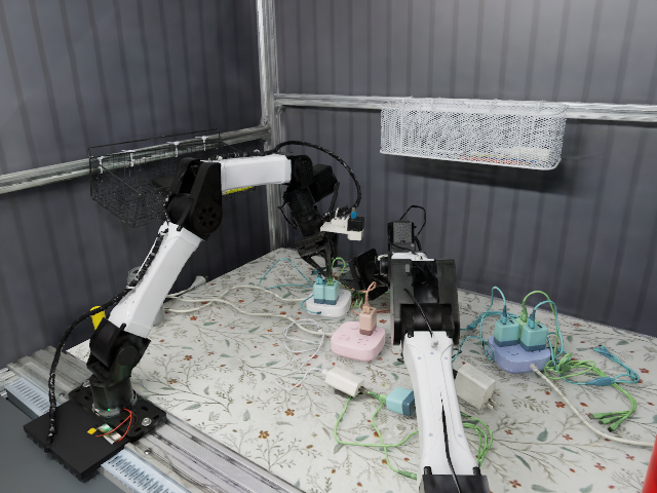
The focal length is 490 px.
Prompt: What's the distance from my viewpoint to the white plug seen at column 348, row 384? Roughly is fine.
Response: 0.85 m

Prompt: Estimate the distance from the camera to the lavender power strip seen at column 516, row 356. Roughly is fine.
Response: 0.92 m

Prompt: What's the depth to the green cable seen at column 412, row 476? Roughly is fine.
Response: 0.69 m

